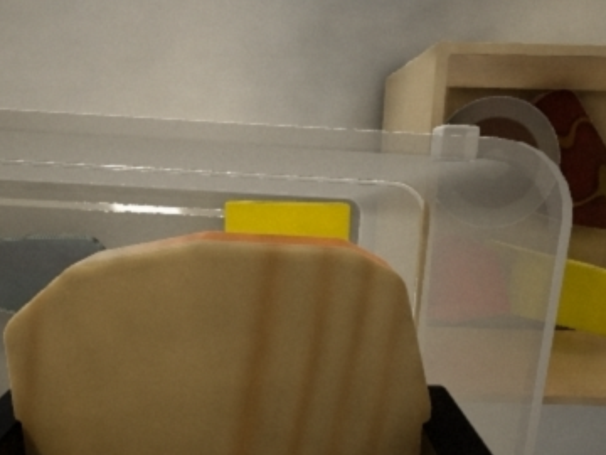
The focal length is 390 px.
**Question:** What's the z-distance of the spot at column 541, row 61 from the camera?
**Answer:** Roughly 0.144 m.

**Question:** What is the distance between the camera and the spot at column 100, row 7?
**Answer:** Close to 0.182 m.

**Question:** What distance is there between the spot at column 541, row 61 and the spot at column 495, row 110?
**Answer:** Around 0.020 m.

